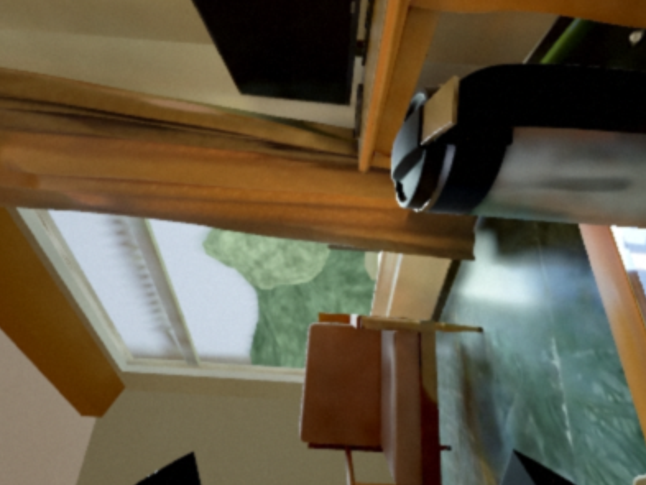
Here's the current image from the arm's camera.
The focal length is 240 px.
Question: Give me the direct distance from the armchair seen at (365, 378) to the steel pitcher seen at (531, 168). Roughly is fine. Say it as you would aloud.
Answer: one hundred forty-six centimetres

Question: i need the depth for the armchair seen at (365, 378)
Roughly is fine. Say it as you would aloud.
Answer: one hundred thirty-six centimetres

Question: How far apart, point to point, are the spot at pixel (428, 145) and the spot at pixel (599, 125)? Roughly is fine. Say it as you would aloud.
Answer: nine centimetres

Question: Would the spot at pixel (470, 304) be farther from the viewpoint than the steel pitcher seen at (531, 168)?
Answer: yep

